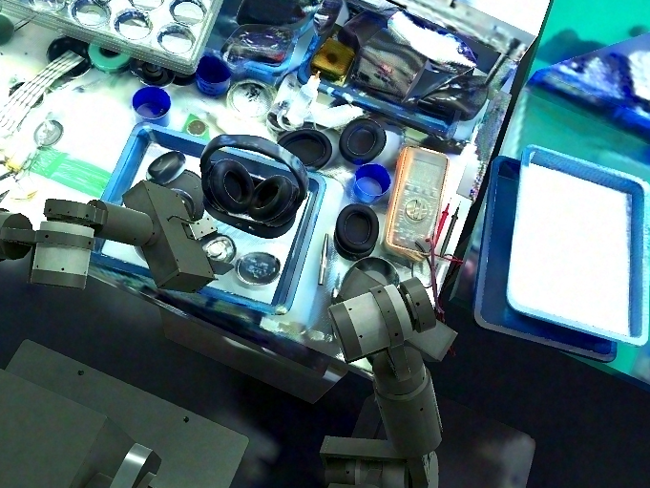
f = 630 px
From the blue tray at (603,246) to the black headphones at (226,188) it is twenty-seven inches.
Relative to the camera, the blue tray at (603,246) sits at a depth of forty-five inches.
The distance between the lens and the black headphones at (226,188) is forty inches.
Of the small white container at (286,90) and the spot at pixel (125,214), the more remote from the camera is the small white container at (286,90).
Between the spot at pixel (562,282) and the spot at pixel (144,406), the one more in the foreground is the spot at pixel (562,282).
